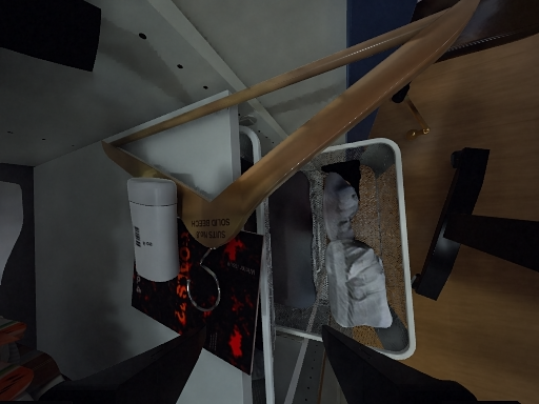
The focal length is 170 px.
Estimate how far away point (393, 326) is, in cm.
38.5
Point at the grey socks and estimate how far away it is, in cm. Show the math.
Position in the image: (337, 217)
Edges: (340, 175), (340, 238)
Span in pixels = 238 - 175 = 63 px
Actual span ~ 15.6 cm
Distance from the camera = focal length * actual span / span in pixels = 170 * 15.6 / 63 = 42.1 cm
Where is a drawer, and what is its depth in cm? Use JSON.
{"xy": [391, 340], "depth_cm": 37.0}
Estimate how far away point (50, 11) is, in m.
0.09
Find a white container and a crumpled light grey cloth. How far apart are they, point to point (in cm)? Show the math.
White container: pixel (150, 226), depth ~ 17.3 cm
Crumpled light grey cloth: pixel (347, 290), depth ~ 40.0 cm
Offset across the image ~ 35.1 cm
Depth offset = 40.0 - 17.3 = 22.7 cm
Straight-line distance = sqrt(offset across the image**2 + depth offset**2) = sqrt(35.1**2 + 22.7**2) = 41.8 cm
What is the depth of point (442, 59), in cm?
41.3
